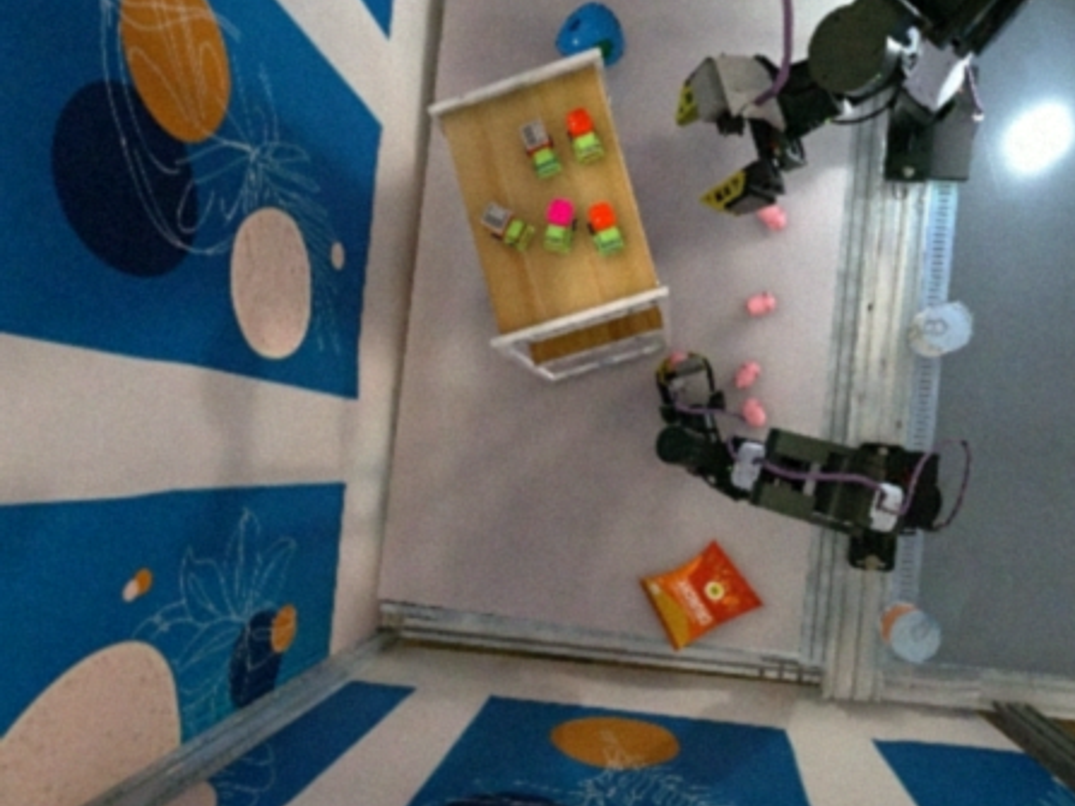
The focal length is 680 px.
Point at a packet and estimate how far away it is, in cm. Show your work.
Position in the image: (684, 607)
Opposite edges: (656, 615), (740, 573)
Span in pixels = √((740 − 656)² + (615 − 573)²) = 94 px
Actual span ≈ 15.3 cm
Depth = focal length × actual span ÷ span in pixels = 680 × 15.3 ÷ 94 = 110.7 cm
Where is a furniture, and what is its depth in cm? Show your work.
Position in the image: (554, 328)
Opposite edges: (474, 242), (634, 197)
Span in pixels = √((634 − 474)² + (242 − 197)²) = 166 px
Actual span ≈ 19.6 cm
Depth = focal length × actual span ÷ span in pixels = 680 × 19.6 ÷ 166 = 80.3 cm
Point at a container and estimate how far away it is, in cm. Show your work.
Position in the image: (900, 629)
Opposite edges: (892, 648), (925, 615)
Span in pixels = √((925 − 892)² + (648 − 615)²) = 47 px
Actual span ≈ 7.0 cm
Depth = focal length × actual span ÷ span in pixels = 680 × 7.0 ÷ 47 = 101.3 cm
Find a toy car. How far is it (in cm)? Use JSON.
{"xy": [585, 140], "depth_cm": 77.1}
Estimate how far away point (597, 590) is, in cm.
114.1
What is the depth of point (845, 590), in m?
1.113
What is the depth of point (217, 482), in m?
0.756
